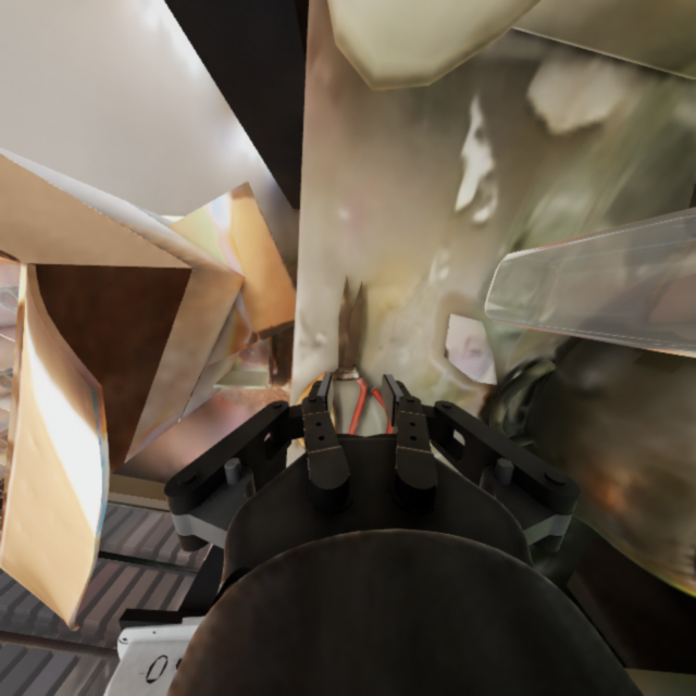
Prompt: Estimate the distance from the camera to the clear bottle @ x=628, y=301. Reply in plain English.
Response: The depth is 9.7 cm.

Prompt: Quick one: depth of the spot at pixel x=324, y=189? Reply in plain English.
Response: About 18.0 cm.

Prompt: From this vantage point, how far off is the paper scrap @ x=463, y=351? Reply in plain English.
Response: Its depth is about 21.4 cm.

Prompt: Looking at this photo, what's the depth of the spot at pixel x=621, y=170? Reply in plain English.
Response: The camera is 17.8 cm from the spot at pixel x=621, y=170.

Prompt: What distance is there between the paper scrap @ x=463, y=351 and the clear bottle @ x=628, y=301? Reply in plain English.
Response: The distance is about 12.0 cm.

Prompt: Which is closer: the spot at pixel x=546, y=38, the spot at pixel x=216, y=498? Reply in plain English.
Response: The spot at pixel x=216, y=498 is nearer.

Prompt: Taking depth into account, what's the distance between the spot at pixel x=324, y=189 and the spot at pixel x=557, y=338? Reply in plain English.
Response: The distance is about 27.8 cm.

